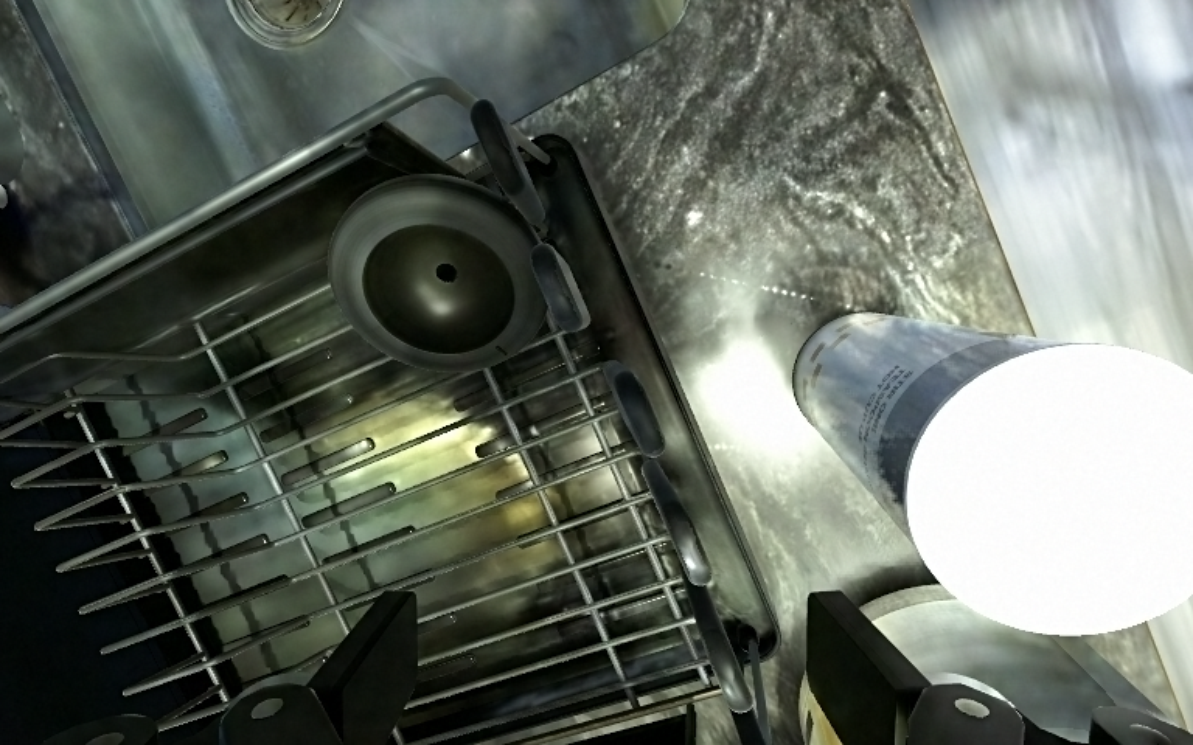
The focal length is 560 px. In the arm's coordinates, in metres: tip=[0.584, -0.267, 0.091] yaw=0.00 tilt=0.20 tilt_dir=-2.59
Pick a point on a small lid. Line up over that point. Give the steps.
Small lid: pixel (454, 287)
Going straight down, the gripper lands at: (644, 478)
Offset right in the image ≈ -0.086 m
Offset up in the image ≈ 0.076 m
Image right, in the arm's axes = (cos(yaw), sin(yaw)) = (cos(0.00), sin(0.00)) = (1.000, 0.000)
Image up, in the arm's axes = (-sin(yaw), cos(yaw)) = (0.000, 1.000)
Move = offset right × image right + offset up × image up = -0.086 × (1.000, 0.000) + 0.076 × (0.000, 1.000) = (-0.086, 0.076) m
Goal = tip + move = (0.584, -0.267) + (-0.086, 0.076) = (0.498, -0.191) m
Length of the move = √((-0.086)² + 0.076²) = 0.115 m
Lined up to begin with (within 0.02 m)? 0.115 ≥ 0.02, so no
